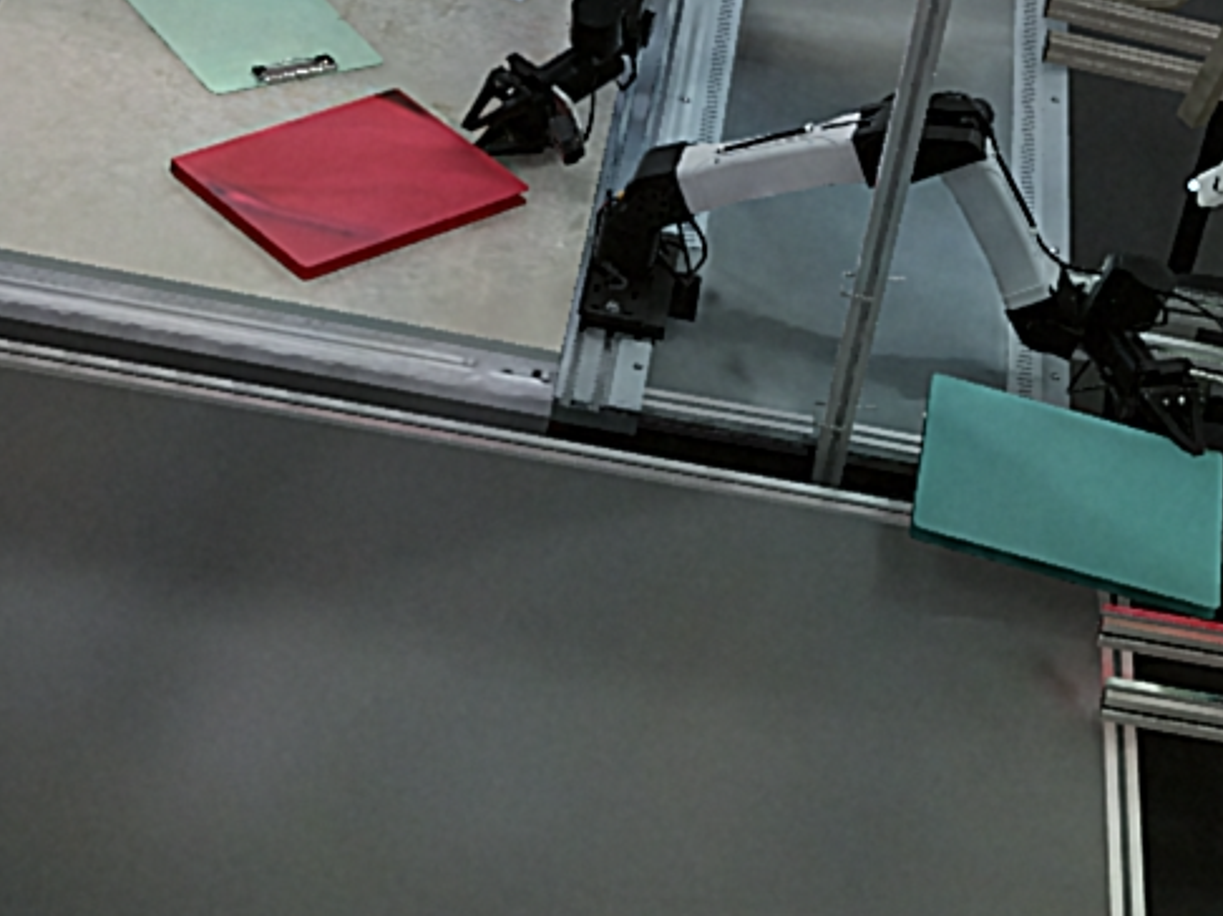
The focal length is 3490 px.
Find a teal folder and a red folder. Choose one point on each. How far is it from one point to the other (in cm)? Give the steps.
Teal folder: pixel (1010, 514), depth ~ 340.0 cm
Red folder: pixel (320, 162), depth ~ 376.8 cm
Offset across the image ~ 81.4 cm
Depth offset = 376.8 - 340.0 = 36.8 cm
Total distance = sqrt(offset across the image**2 + depth offset**2) = sqrt(81.4**2 + 36.8**2) = 89.3 cm
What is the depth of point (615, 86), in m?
4.055
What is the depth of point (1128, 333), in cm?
361.6
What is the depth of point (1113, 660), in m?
3.359
